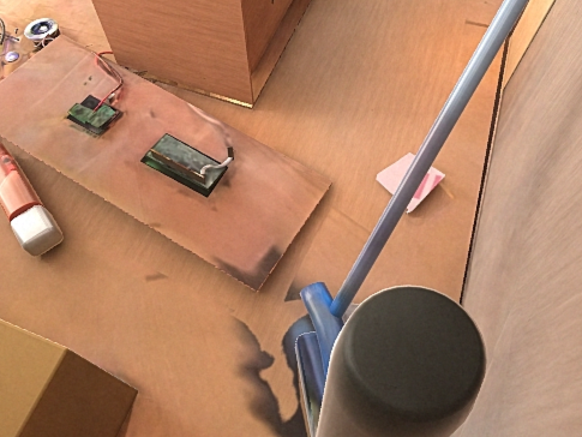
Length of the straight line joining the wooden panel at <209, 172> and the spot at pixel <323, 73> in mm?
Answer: 347
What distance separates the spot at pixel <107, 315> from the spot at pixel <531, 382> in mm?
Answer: 605
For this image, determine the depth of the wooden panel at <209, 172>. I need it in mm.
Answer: 864
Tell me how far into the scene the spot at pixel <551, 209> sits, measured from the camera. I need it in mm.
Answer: 561
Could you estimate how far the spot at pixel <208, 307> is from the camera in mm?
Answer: 809
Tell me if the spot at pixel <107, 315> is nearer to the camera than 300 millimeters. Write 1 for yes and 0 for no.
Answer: 0
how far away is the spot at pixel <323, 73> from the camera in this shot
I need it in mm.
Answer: 1040
